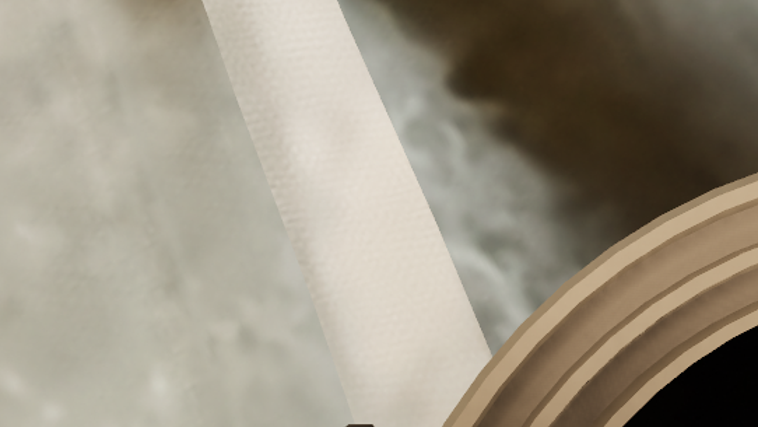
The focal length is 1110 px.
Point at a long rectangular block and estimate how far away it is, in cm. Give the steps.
Pixel: (428, 349)
Opposite edges: (273, 195), (402, 148)
Span in pixels = √((402 − 273)² + (195 − 148)²) = 137 px
Real span ≈ 4.8 cm
Depth = focal length × real span ÷ span in pixels = 1110 × 4.8 ÷ 137 = 38.9 cm
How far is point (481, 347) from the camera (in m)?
0.372
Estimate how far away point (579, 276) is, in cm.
9.2
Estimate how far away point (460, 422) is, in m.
0.090
